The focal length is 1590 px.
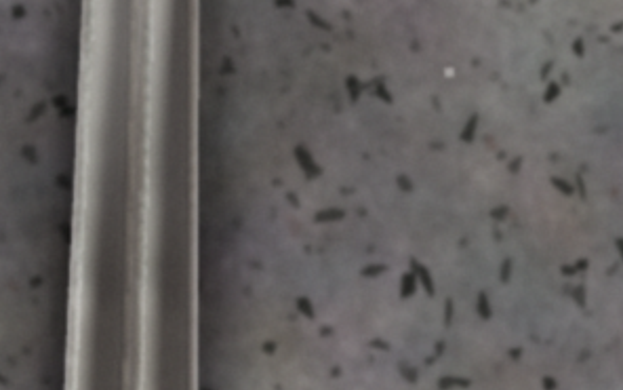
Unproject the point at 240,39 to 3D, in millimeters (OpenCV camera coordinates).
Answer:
(-7, -16, 158)

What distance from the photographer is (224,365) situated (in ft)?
0.514

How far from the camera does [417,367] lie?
15.8 cm

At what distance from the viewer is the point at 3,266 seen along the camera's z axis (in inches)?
6.10

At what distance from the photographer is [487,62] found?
0.160 m

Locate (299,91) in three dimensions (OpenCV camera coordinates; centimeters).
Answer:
(-0.1, -1.0, 15.8)

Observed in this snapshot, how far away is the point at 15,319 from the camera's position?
0.155 metres

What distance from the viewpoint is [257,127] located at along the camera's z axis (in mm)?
158

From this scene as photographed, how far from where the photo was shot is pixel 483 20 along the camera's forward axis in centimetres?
16.0

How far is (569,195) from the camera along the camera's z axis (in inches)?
6.32

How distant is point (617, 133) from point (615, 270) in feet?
0.045

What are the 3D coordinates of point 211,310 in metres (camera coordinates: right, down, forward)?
(-0.010, 0.011, 0.157)

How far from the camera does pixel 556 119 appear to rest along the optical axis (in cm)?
16.1

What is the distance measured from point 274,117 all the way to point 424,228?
0.019 meters
